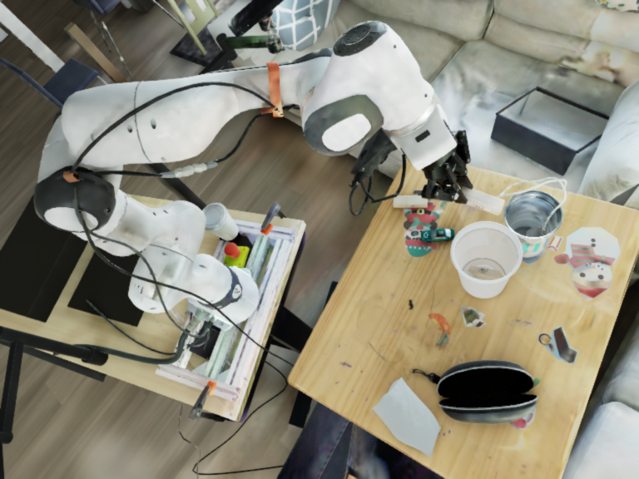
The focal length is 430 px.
[INFO] real distance the grey sheet at pixel (x=417, y=435) to the black case at pixel (x=503, y=400): 0.16 meters.
[INFO] Distance (the tub at pixel (x=218, y=213), the white plastic bucket at pixel (x=468, y=246)): 0.74 meters.
[INFO] closer one (the tub at pixel (x=218, y=213), the grey sheet at pixel (x=417, y=435)): The grey sheet.
[INFO] camera range to the black case at pixel (x=503, y=400): 0.77 meters.
[INFO] nearer the camera, point (x=238, y=107) or the white plastic bucket at pixel (x=468, y=246): Point (x=238, y=107).
[INFO] estimated 3D distance, point (x=493, y=144) to the wooden block at pixel (x=483, y=203): 1.01 meters.
[INFO] est. distance point (x=550, y=70) to point (x=272, y=425): 1.84 meters.
